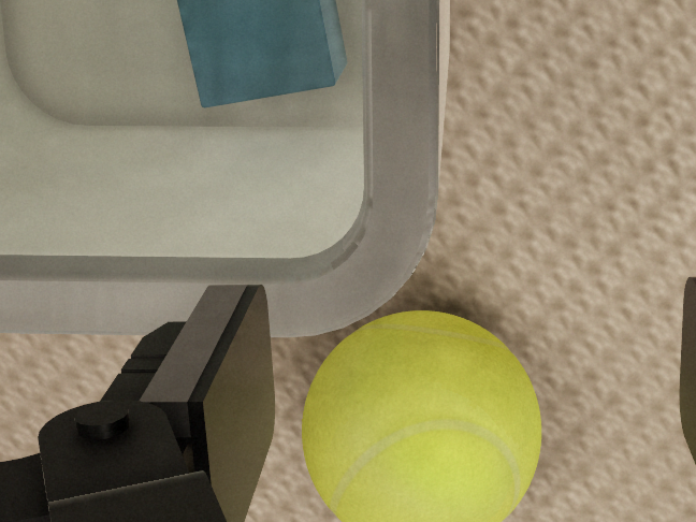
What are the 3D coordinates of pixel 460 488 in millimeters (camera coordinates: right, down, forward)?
(29, 58, 304)

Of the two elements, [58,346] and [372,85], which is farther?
[58,346]

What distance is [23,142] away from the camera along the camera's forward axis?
1.046ft

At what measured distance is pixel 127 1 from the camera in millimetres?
334

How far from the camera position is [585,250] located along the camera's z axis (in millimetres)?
349

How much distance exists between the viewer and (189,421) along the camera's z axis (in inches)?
4.76

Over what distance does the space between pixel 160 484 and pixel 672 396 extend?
0.292m

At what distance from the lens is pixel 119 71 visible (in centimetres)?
34.0

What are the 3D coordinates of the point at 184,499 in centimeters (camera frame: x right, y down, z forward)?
(-1.2, 1.8, 9.0)

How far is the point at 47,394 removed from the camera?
1.245 feet

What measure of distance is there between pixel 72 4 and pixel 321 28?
8.2 cm

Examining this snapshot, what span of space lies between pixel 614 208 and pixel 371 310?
0.565 ft

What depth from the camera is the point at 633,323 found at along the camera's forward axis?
35.4 centimetres

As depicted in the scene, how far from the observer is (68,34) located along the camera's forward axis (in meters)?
0.338

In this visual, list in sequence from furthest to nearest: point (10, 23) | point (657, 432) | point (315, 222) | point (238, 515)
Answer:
1. point (657, 432)
2. point (10, 23)
3. point (315, 222)
4. point (238, 515)

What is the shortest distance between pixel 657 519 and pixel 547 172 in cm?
11.9

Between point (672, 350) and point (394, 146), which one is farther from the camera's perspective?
point (672, 350)
